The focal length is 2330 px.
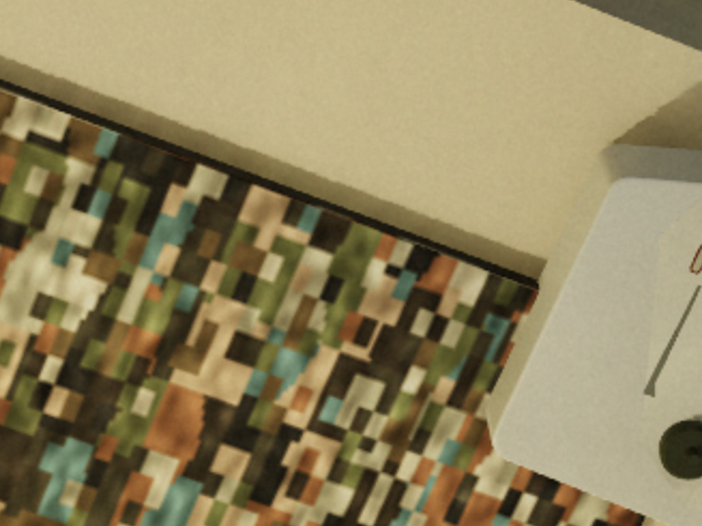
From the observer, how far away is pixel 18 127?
110.3cm

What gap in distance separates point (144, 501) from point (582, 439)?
22.3 centimetres

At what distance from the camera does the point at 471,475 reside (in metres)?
1.178

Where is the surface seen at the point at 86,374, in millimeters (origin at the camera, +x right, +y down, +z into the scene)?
(-130, 55, 1151)

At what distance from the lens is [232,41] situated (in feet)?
3.625

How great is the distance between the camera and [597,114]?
44.24 inches

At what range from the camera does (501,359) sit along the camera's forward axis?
3.788 feet

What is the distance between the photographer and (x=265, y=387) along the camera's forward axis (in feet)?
3.794

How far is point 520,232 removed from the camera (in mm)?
1145

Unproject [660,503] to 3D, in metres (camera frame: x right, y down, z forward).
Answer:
(0.152, 0.118, 1.148)

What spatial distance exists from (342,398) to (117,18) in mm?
220

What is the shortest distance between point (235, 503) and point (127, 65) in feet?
0.760

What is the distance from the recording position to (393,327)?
114.7cm

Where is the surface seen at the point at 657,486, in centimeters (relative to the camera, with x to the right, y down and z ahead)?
(15.1, 11.0, 114.4)

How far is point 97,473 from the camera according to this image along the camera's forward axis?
1171mm

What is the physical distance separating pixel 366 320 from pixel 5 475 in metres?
0.197
